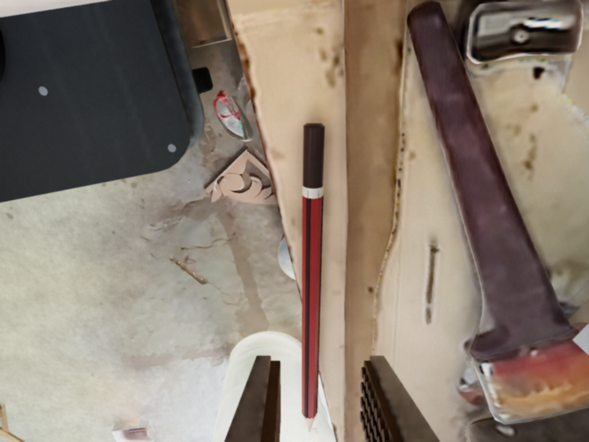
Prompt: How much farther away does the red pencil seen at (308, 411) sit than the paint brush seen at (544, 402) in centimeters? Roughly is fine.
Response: The red pencil seen at (308, 411) sits 3 cm further back.

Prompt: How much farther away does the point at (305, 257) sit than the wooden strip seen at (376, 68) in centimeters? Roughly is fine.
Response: The point at (305, 257) sits 3 cm further back.

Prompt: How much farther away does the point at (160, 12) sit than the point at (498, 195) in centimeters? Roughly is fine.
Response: The point at (160, 12) sits 45 cm further back.

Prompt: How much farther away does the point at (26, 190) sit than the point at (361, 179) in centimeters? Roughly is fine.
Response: The point at (26, 190) sits 46 cm further back.

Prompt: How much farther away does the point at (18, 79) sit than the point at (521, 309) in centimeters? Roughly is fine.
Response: The point at (18, 79) sits 38 cm further back.

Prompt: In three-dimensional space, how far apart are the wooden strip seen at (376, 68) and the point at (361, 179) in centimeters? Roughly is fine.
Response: Looks like 4 cm.

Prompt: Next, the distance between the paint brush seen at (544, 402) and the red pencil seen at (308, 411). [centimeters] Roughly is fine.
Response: About 11 cm, straight-line.

